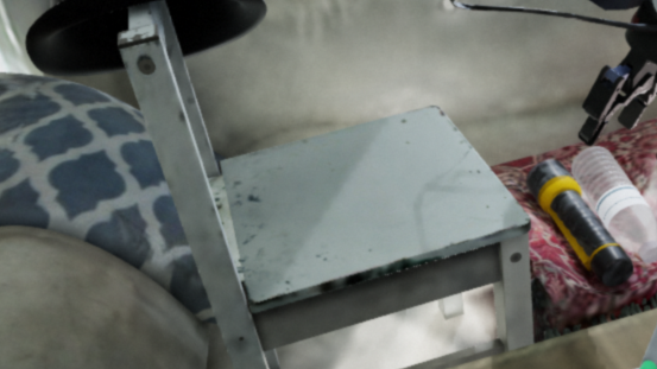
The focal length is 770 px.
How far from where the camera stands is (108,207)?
38.32 inches

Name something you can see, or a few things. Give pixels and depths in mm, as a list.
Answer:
- clear plastic water bottle [624,201]: 997 mm
- white wooden chair [277,229]: 747 mm

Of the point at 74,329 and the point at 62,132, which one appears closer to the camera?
the point at 74,329

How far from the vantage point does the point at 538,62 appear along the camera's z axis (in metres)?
1.195

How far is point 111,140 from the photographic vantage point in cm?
104.4

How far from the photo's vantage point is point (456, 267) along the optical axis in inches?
27.52

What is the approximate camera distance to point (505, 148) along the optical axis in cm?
124.7

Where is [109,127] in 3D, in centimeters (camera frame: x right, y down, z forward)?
(-29.7, -7.7, 106.6)

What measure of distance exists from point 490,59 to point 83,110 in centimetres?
60.5

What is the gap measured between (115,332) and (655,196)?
0.724m

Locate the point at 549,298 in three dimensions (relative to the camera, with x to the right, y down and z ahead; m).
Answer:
(0.267, 0.138, 0.915)

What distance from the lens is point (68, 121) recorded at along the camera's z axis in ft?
3.438

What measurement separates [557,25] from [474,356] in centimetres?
62.5

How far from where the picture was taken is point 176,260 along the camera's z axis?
0.989 meters

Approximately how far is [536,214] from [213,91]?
51.9cm

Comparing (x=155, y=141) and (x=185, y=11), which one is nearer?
(x=155, y=141)

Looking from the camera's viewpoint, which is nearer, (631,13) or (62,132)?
(62,132)

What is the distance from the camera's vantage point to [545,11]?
2.517ft
